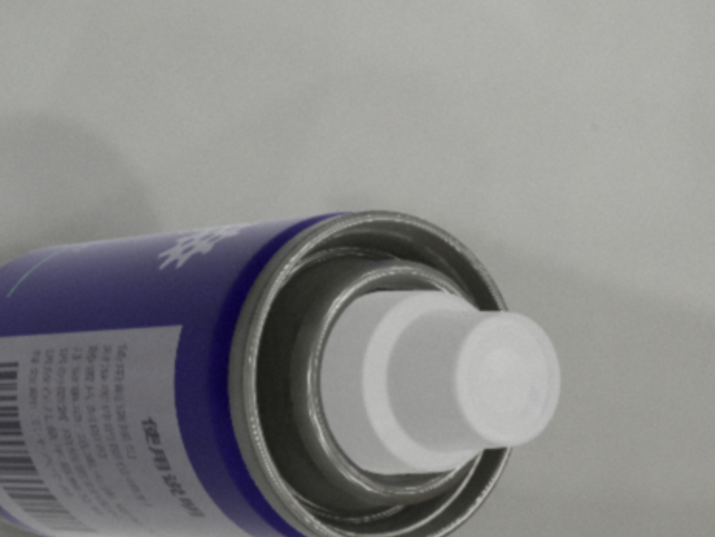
> Could you check if the blue spray can seen at x=197, y=418 is closer to the camera than 0.1 m?
1. No
2. Yes
1.
> Which is closer to where the photo was taken from, the spot at x=104, y=75 or the spot at x=160, y=417?
1. the spot at x=160, y=417
2. the spot at x=104, y=75
1.
> Is the spot at x=2, y=140 set back farther from the camera than the spot at x=681, y=435?
1. No
2. Yes
1.
> I want to know how far the spot at x=132, y=389 is from the camera.
1. 0.352 m
2. 0.658 m
1.
> Estimate the distance from the camera to the spot at x=290, y=420.
1. 0.556 m
2. 0.337 m
2.
> distance from the spot at x=413, y=59 to the spot at x=132, y=389?
1. 0.067 m
2. 0.130 m
2.
> what is distance of the spot at x=413, y=59 to the camera
1. 0.464 m
2. 0.291 m
1.
